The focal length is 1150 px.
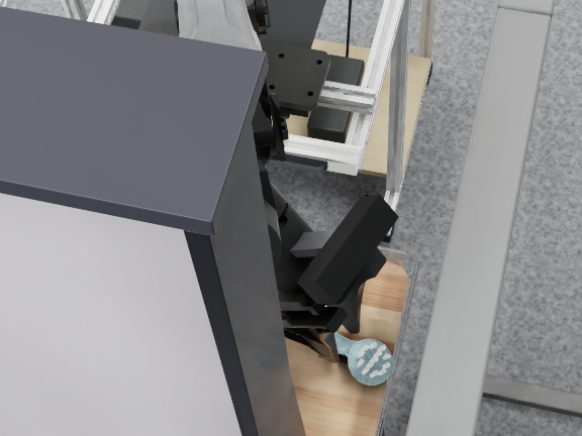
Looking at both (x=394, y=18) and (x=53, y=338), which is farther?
(x=394, y=18)

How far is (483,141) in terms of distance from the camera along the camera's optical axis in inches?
33.89

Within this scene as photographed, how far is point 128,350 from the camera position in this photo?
696mm

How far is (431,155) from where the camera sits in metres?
1.838

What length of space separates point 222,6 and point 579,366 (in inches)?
39.62

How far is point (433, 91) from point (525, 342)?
461 mm

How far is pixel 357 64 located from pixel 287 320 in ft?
2.946

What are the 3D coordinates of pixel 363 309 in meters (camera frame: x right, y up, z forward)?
(0.066, -0.084, 1.057)

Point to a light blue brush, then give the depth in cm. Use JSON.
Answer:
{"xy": [375, 354], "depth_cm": 101.3}

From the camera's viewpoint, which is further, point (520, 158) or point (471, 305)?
point (520, 158)

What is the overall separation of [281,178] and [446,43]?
0.376m

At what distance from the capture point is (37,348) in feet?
2.415

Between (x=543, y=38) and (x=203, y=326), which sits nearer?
(x=203, y=326)

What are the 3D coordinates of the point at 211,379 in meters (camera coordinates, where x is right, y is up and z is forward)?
(-0.048, -0.099, 0.704)

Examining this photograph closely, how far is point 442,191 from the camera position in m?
1.805

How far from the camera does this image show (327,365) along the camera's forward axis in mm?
1032

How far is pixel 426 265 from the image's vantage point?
5.718ft

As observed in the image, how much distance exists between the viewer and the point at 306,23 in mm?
1224
